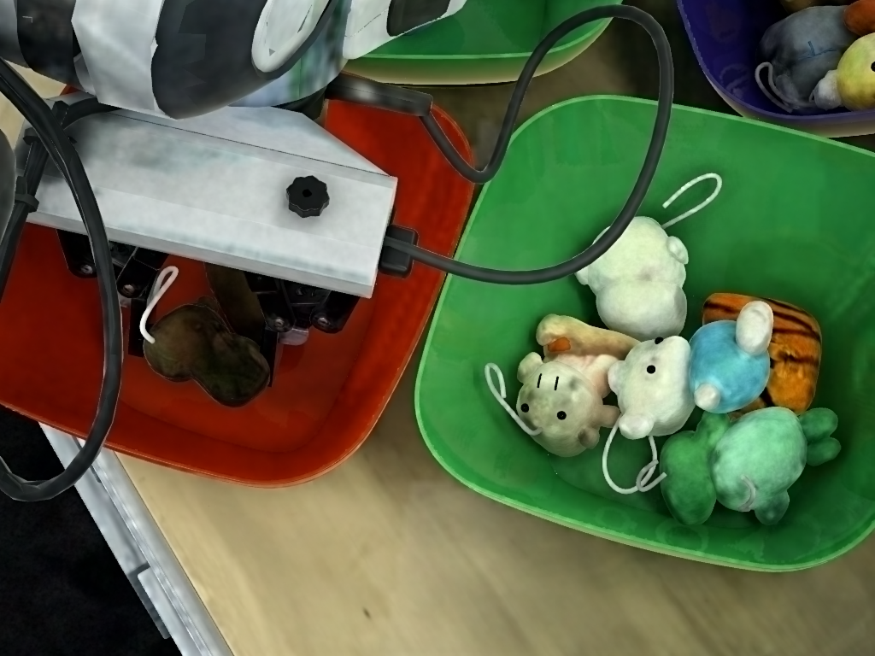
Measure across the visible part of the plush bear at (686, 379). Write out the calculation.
Real span ≈ 8.7 cm
Edges: (606, 441), (772, 313)
Span in the image = sqrt((772 - 606)^2 + (441 - 313)^2) = 210 px
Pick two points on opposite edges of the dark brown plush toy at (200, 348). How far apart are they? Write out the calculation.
Real span ≈ 5.9 cm
Edges: (148, 305), (257, 397)
Span in the image = sqrt((257 - 148)^2 + (397 - 305)^2) = 143 px
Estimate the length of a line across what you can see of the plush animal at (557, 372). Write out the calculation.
Real span ≈ 5.8 cm
Edges: (535, 441), (576, 318)
Span in the image = sqrt((576 - 535)^2 + (441 - 318)^2) = 130 px
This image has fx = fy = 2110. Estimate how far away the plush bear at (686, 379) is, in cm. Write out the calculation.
Distance from the camera = focal length * real span / span in the image = 2110 * 8.7 / 210 = 87.4 cm
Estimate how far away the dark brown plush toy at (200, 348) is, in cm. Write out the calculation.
Distance from the camera = focal length * real span / span in the image = 2110 * 5.9 / 143 = 87.1 cm
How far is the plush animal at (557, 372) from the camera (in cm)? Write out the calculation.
Distance from the camera = focal length * real span / span in the image = 2110 * 5.8 / 130 = 94.1 cm
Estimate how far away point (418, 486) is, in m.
0.914
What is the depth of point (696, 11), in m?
0.955
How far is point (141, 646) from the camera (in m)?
1.829
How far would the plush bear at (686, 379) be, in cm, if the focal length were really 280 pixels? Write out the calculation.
Distance from the camera = focal length * real span / span in the image = 280 * 8.7 / 210 = 11.6 cm
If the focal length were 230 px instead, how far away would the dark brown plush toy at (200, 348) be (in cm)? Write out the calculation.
Distance from the camera = focal length * real span / span in the image = 230 * 5.9 / 143 = 9.5 cm
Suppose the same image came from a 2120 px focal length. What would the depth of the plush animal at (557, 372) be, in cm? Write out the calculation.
Distance from the camera = focal length * real span / span in the image = 2120 * 5.8 / 130 = 94.6 cm
